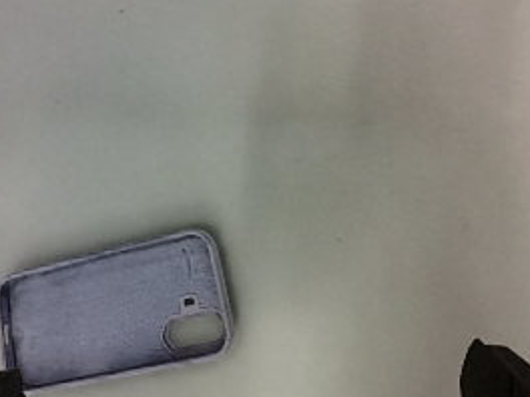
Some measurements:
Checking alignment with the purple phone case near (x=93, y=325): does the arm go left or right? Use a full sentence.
With the gripper as reference, the purple phone case near (x=93, y=325) sits to the left.
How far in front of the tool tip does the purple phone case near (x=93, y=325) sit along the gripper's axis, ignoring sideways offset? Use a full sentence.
Only counting the approach direction, the purple phone case near (x=93, y=325) is forward of the fingertip plane by 0.146 m.
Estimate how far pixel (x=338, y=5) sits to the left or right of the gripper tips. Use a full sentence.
Seen from the wrist camera, pixel (x=338, y=5) is offset from the fingertips by 0.063 m right.
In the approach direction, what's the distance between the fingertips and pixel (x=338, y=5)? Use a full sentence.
Depth-wise, along the approach, pixel (x=338, y=5) lies in front of the fingers by 0.231 m.
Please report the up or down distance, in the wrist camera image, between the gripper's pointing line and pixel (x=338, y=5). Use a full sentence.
Measured in the wrist cam image, pixel (x=338, y=5)'s vertical distance from the end effector's aim line is 0.063 m up.
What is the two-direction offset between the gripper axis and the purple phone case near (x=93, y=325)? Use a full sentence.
To line the gripper up with the purple phone case near (x=93, y=325) in its own frame, it should move 0.092 m left and 0.122 m down.
